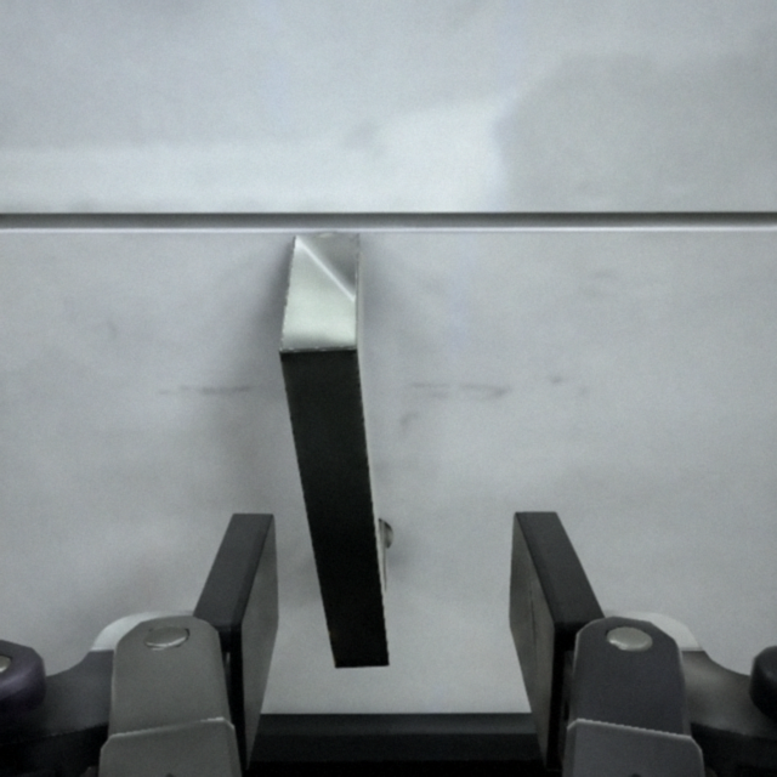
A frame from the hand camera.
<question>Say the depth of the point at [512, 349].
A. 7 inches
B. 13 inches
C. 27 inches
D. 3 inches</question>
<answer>A</answer>
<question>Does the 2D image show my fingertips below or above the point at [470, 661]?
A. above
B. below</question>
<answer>A</answer>
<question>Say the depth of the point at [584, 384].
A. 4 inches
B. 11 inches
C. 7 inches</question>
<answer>C</answer>
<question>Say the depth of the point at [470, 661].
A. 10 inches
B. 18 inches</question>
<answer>A</answer>
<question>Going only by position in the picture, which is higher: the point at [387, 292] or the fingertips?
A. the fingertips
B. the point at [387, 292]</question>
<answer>B</answer>
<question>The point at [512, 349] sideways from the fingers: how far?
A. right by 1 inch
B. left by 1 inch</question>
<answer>A</answer>
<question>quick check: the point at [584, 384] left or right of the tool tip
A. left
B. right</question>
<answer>B</answer>
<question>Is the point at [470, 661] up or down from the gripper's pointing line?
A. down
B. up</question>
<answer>A</answer>
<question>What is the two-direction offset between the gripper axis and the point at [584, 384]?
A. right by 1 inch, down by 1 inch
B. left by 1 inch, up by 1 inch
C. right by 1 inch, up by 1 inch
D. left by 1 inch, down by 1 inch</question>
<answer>C</answer>
